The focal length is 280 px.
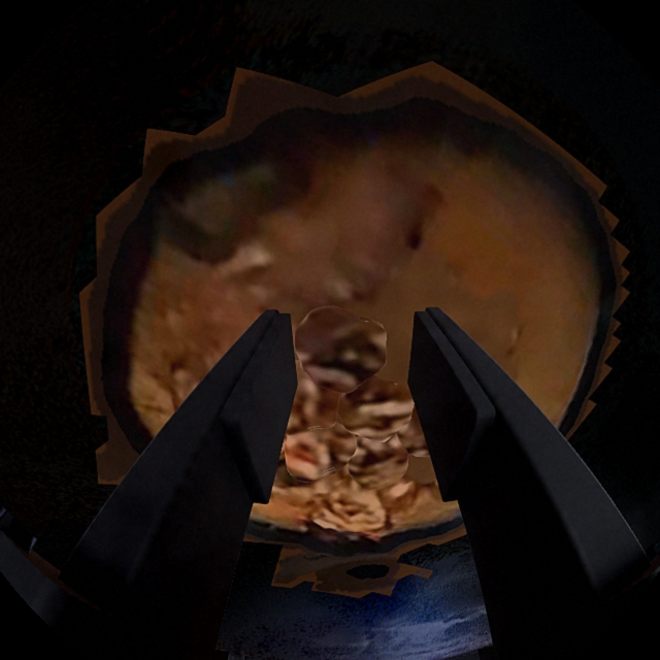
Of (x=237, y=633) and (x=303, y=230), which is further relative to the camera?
(x=237, y=633)

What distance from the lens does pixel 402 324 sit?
94mm

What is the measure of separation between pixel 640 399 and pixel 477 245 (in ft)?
0.425

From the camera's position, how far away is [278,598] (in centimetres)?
12.0

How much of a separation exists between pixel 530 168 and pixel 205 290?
112 mm

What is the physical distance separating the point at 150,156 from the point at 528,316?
0.135m

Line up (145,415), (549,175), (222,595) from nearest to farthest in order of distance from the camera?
(222,595) → (549,175) → (145,415)

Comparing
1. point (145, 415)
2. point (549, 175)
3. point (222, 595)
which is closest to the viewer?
point (222, 595)

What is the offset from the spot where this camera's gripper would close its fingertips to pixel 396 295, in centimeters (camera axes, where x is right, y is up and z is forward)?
(1.6, 1.7, 1.5)

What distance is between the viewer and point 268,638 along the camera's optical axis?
0.104 m

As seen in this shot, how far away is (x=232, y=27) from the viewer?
0.119 feet

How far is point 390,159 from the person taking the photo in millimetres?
68

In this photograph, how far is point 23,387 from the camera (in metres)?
0.061

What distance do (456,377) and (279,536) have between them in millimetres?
148

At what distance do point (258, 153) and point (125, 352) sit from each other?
81 millimetres

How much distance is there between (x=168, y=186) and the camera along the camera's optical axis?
0.206 feet

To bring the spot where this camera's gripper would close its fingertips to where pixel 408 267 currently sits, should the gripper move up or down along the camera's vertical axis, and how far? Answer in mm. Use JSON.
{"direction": "up", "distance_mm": 25}

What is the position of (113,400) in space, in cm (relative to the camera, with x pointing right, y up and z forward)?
(-8.7, -2.8, 8.8)

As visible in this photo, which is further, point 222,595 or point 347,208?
point 347,208

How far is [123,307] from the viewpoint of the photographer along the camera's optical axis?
77 millimetres

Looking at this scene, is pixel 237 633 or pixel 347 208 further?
pixel 237 633

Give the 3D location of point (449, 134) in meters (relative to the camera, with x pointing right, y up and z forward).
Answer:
(0.034, 0.056, 0.062)

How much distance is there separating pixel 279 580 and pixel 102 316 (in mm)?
175

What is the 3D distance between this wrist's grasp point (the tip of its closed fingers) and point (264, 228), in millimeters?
43

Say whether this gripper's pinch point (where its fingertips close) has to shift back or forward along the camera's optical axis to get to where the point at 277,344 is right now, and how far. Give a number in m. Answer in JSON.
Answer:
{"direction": "back", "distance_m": 0.018}

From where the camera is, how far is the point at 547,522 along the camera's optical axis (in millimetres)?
18

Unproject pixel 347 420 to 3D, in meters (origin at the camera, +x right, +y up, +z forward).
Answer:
(0.006, -0.034, 0.103)
